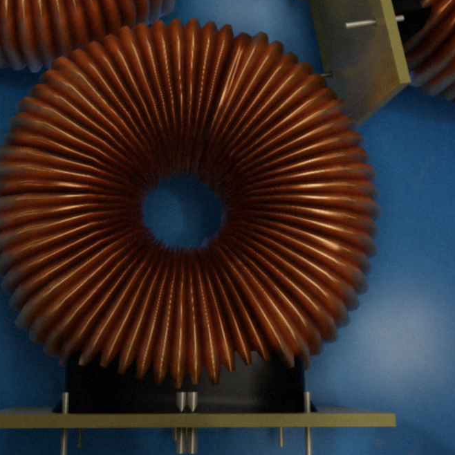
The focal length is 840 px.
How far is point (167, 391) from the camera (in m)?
0.10
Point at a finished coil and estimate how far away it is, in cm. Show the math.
Location: (291, 227)
Opposite edges: (185, 26), (186, 439)
Apparent span = sqrt((186 - 185)^2 + (439 - 26)^2) = 413 px
Physical span: about 5.4 cm
Depth = focal length * physical span / apparent span = 840 * 5.4 / 413 = 11.0 cm
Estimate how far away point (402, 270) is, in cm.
13.5
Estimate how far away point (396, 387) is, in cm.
13.1
